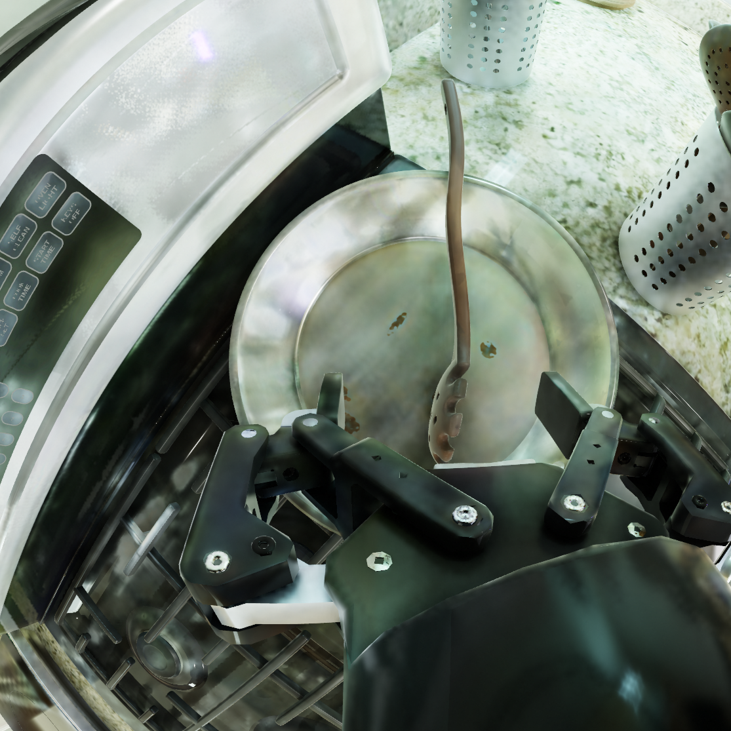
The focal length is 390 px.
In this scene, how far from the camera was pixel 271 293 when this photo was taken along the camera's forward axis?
0.928 ft

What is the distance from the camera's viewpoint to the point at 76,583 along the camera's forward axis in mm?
306

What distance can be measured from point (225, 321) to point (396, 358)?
0.515 feet

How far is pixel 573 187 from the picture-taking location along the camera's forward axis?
32.6 centimetres

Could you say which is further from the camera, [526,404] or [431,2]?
[431,2]

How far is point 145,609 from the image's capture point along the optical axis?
33.4 centimetres

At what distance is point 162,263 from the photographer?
0.203m

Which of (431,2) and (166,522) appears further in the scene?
(431,2)

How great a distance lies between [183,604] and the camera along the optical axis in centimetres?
29.1

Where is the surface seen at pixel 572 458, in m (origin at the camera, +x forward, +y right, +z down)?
(0.087, 0.053, 0.024)

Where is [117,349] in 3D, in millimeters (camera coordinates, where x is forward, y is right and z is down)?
(213, -160, -10)

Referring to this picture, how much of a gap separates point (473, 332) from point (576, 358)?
0.271 ft

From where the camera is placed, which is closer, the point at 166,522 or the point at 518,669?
the point at 518,669

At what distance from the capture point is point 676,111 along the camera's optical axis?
323 mm

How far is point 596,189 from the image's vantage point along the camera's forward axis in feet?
1.055

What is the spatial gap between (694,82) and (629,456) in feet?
2.226

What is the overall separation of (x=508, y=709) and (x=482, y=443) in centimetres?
26.0
